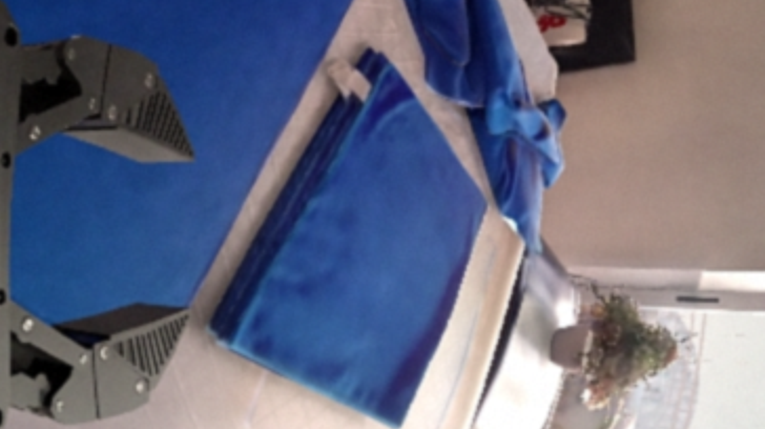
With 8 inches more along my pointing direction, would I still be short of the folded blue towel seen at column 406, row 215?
Yes
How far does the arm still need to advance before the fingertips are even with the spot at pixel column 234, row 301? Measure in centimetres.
Around 17.8 centimetres
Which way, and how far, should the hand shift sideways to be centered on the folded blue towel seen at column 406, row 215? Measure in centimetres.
Right by 12.7 centimetres
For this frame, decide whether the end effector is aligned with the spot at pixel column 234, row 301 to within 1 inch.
No
